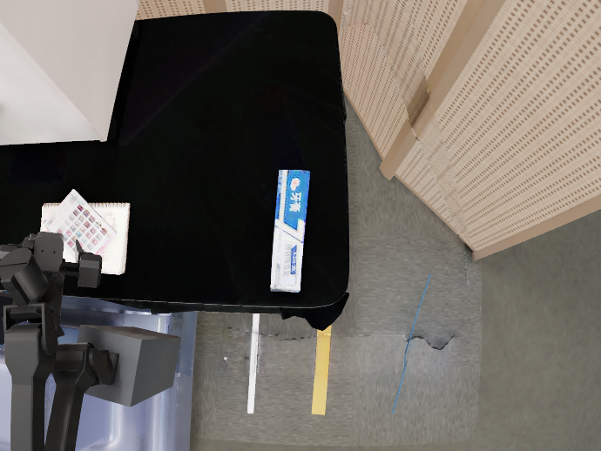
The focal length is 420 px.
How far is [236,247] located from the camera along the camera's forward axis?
2.648 feet

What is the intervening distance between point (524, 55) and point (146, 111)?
0.82 m

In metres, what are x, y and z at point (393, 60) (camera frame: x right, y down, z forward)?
(0.284, -0.487, 1.171)

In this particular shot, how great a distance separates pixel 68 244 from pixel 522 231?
1.23 m

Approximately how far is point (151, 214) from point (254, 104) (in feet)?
1.06

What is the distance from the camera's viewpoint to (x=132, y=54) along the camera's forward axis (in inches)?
35.91

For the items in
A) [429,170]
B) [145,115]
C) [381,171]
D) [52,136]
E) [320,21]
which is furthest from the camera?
[381,171]

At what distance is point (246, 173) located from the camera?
33.24 inches

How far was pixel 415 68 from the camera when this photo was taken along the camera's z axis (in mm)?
1074

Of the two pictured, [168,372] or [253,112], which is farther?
[168,372]

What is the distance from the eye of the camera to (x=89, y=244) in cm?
77.1

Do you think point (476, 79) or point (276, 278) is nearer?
point (276, 278)

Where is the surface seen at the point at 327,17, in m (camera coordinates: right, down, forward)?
(0.078, -0.508, 0.951)

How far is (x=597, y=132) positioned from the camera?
0.71m

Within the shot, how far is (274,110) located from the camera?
2.893 feet

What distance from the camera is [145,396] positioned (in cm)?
81.8

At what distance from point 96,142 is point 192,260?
35.9 centimetres
